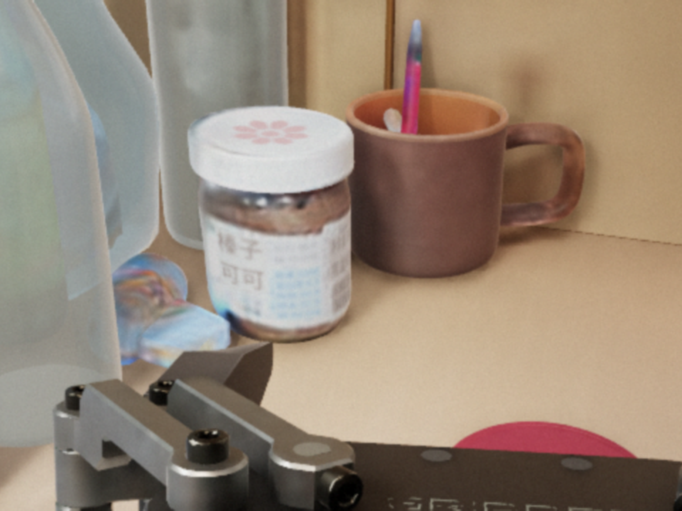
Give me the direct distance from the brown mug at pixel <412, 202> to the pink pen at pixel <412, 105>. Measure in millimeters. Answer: 74 mm
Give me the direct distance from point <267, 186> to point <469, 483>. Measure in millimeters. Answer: 345 mm
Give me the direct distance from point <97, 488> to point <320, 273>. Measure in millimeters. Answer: 339 mm
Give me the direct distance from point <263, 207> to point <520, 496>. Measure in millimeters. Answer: 357 mm
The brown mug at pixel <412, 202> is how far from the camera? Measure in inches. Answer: 21.9 in
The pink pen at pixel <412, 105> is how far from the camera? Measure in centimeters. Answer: 59.8 cm
